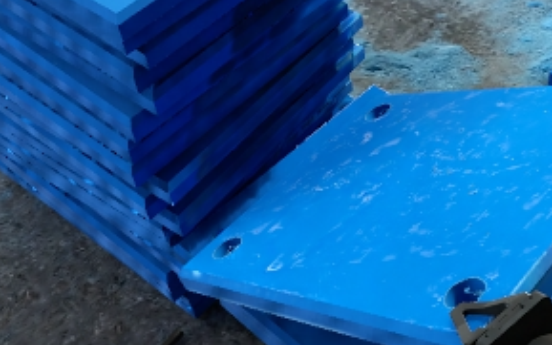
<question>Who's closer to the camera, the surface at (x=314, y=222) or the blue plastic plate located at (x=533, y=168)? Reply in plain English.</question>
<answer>The blue plastic plate located at (x=533, y=168) is nearer the lens.</answer>
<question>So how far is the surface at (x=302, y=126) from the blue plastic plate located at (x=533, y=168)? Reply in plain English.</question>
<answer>The distance is about 513 mm.</answer>
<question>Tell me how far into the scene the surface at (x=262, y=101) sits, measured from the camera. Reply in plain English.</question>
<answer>Roughly 1171 mm.</answer>
